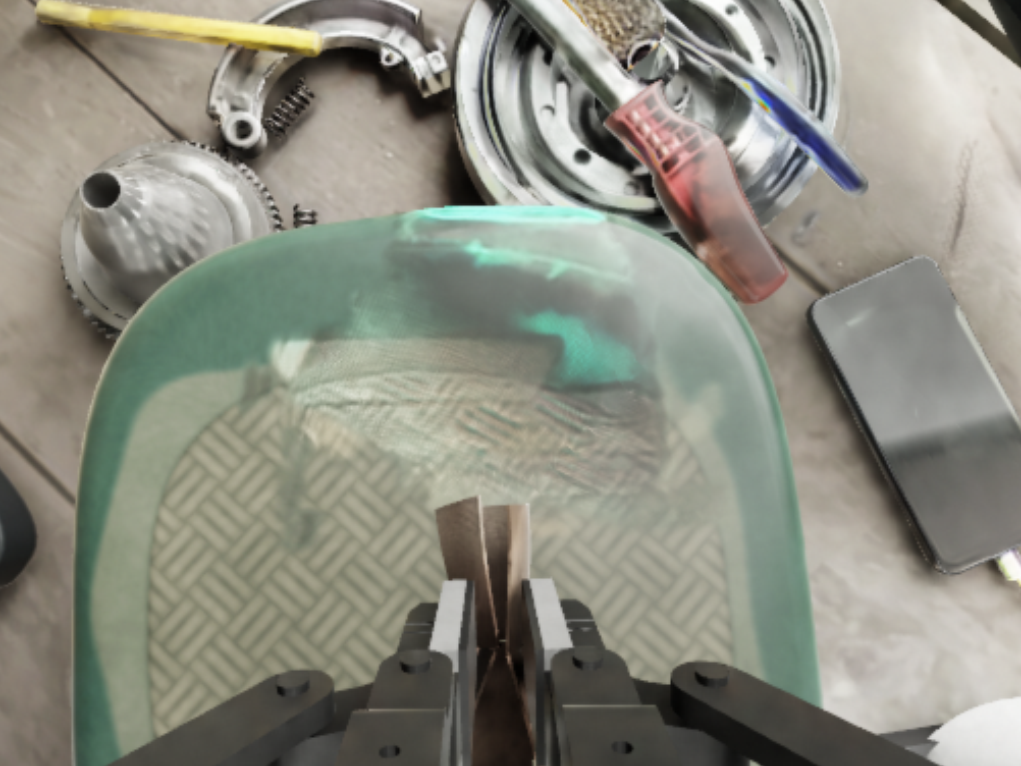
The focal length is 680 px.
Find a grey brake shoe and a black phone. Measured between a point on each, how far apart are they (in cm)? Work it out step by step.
Grey brake shoe: pixel (363, 21), depth ≈ 35.5 cm
Black phone: pixel (907, 416), depth ≈ 33.6 cm
Offset across the image ≈ 34.0 cm
Depth offset = 35.5 - 33.6 = 1.9 cm
Distance = sqrt(offset across the image^2 + depth offset^2) = sqrt(34.0^2 + 1.9^2) = 34.1 cm
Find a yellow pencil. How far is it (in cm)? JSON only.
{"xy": [247, 35], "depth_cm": 34.0}
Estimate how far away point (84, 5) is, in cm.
36.0
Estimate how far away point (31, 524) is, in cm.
33.7
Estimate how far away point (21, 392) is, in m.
0.351
